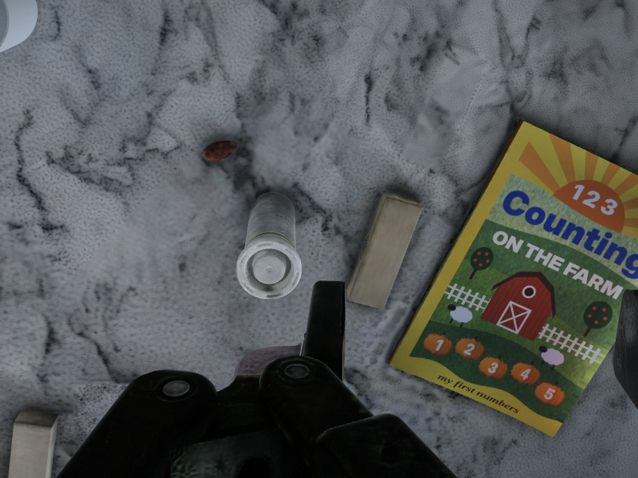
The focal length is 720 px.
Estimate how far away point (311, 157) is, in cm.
44.9
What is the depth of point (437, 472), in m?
0.086
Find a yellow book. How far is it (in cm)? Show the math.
Position in the image: (550, 243)
Edges: (480, 402), (611, 162)
Size in pixels = √((611 - 480)² + (402 - 162)²) = 273 px
True size ≈ 19.0 cm
Distance = focal length × true size / size in pixels = 720 × 19.0 / 273 = 50.1 cm
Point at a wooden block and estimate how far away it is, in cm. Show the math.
Position in the image: (394, 207)
Edges: (364, 304), (404, 195)
Size in pixels = √((404 - 364)² + (304 - 195)²) = 116 px
True size ≈ 7.7 cm
Distance = focal length × true size / size in pixels = 720 × 7.7 / 116 = 47.8 cm
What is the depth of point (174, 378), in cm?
11.3
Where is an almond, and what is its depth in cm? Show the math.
Position in the image: (226, 147)
Edges: (204, 156), (236, 145)
Size in pixels = √((236 - 204)² + (156 - 145)²) = 34 px
True size ≈ 2.0 cm
Distance = focal length × true size / size in pixels = 720 × 2.0 / 34 = 42.4 cm
